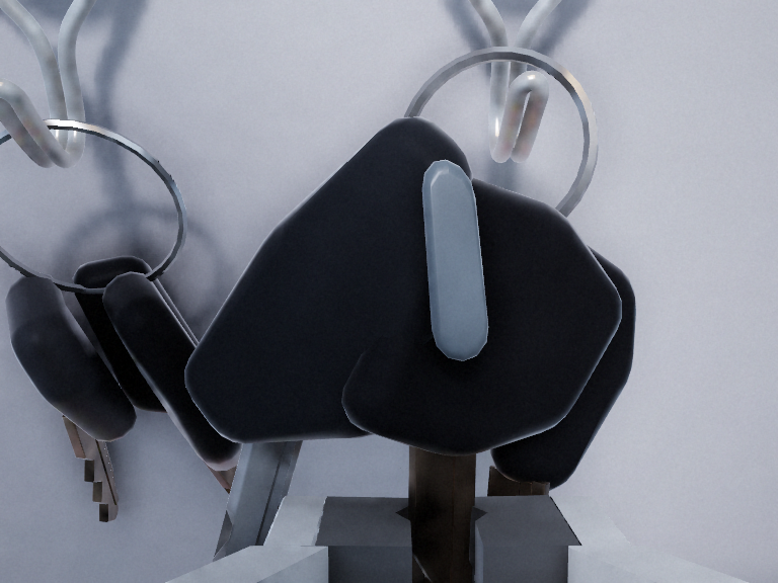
Prompt: Give the up/down error between the gripper's forward axis and the car keys at [49, 336], measured in the wrist camera view. In centimeters, please. Count down as positive.
Response: -2.5

Prompt: How should I move, left or right, to get my gripper in line with the car keys at [49, 336]?
Response: left

Prompt: Could you estimate how far the car keys at [49, 336] is from the camera? In centimeters, please.
Response: 10.0

